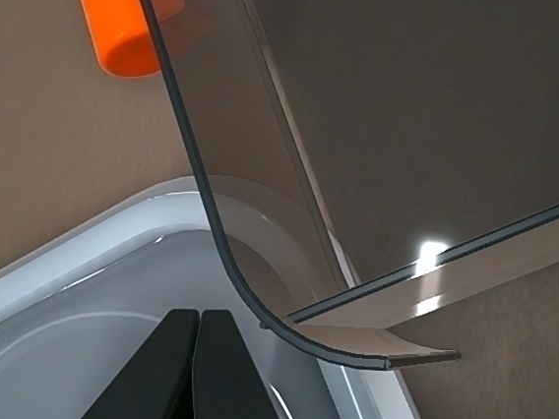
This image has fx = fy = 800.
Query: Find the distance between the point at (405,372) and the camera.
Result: 13.2 cm
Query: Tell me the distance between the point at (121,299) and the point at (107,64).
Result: 4.8 cm
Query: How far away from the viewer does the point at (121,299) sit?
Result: 15.2 cm
